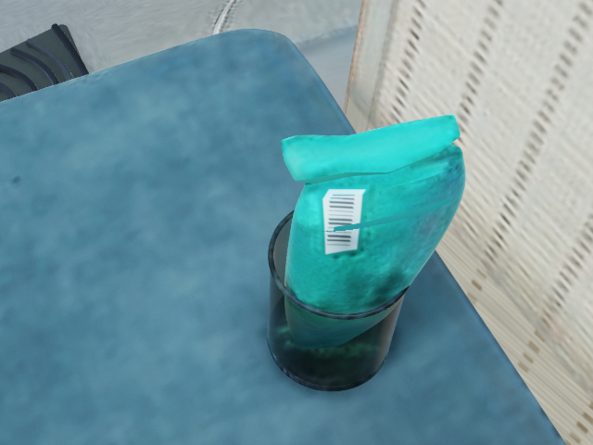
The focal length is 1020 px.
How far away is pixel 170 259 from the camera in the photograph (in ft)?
2.342

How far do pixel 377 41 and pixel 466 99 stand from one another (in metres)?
0.096

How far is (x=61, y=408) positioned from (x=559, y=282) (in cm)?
38.3

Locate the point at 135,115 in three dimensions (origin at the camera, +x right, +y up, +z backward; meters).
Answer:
(-0.125, 0.083, -0.794)

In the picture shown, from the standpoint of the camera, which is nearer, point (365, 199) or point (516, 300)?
point (365, 199)

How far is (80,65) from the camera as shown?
6.097 feet

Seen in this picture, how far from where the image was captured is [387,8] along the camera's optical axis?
78.2 cm

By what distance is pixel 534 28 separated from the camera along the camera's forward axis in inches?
26.39

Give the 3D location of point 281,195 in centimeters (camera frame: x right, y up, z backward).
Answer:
(-1.1, 2.0, -75.3)

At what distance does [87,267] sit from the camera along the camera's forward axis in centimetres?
70.6

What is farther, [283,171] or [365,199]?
[283,171]

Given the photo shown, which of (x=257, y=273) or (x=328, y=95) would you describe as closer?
(x=257, y=273)

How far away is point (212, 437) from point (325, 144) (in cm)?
21.1

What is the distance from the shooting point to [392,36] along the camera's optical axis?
0.800 m

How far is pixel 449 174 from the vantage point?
553 millimetres

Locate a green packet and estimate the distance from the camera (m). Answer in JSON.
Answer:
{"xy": [408, 199], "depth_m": 0.549}

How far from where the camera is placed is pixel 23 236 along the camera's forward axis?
28.30 inches

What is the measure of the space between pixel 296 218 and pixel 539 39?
0.232 m
